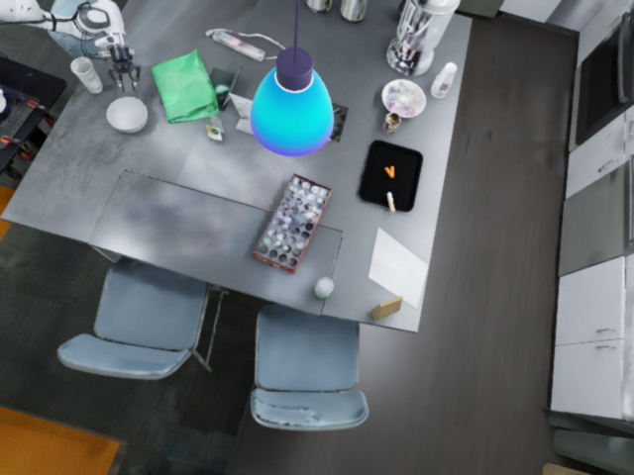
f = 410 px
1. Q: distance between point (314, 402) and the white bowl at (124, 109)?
Straight-line distance, point (314, 402) to the white bowl at (124, 109): 5.2 ft.
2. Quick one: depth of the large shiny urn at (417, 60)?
From where the picture was taken, the large shiny urn at (417, 60) is about 6.7 ft away.
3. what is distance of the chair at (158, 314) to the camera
By my estimate, the chair at (158, 314) is 6.4 ft from the camera.
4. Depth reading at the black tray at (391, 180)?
The range from the camera to the black tray at (391, 180) is 6.2 ft.
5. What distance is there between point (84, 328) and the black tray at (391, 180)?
The vector from point (84, 328) to the black tray at (391, 180) has a length of 6.7 ft.
